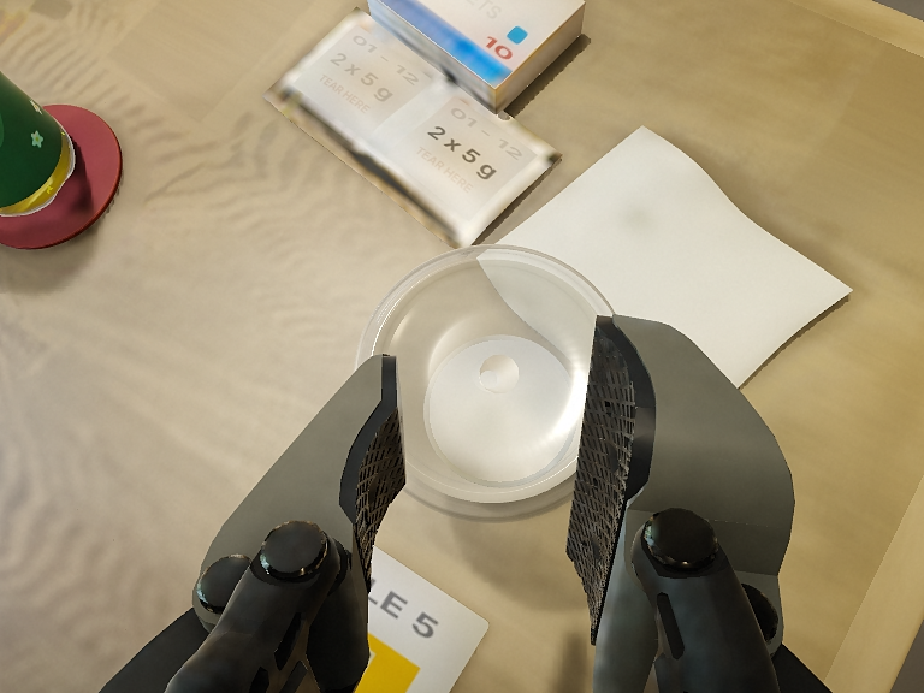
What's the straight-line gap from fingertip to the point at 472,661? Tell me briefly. Looks like 21.2 centimetres.
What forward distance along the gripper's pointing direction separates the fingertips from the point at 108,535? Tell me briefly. 7.2 centimetres along the approach axis.
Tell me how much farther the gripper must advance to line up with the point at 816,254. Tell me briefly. 19.1 centimetres or so.
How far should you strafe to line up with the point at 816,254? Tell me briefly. 15.5 centimetres to the right, more or less.
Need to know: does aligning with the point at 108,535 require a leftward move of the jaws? Yes
